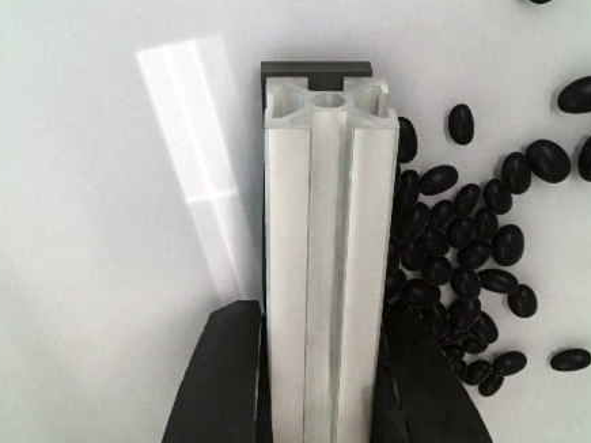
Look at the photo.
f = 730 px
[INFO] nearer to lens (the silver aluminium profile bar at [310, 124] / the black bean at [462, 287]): the silver aluminium profile bar
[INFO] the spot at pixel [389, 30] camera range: 124 millimeters
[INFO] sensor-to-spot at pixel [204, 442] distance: 116 millimeters
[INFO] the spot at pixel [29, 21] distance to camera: 122 millimeters
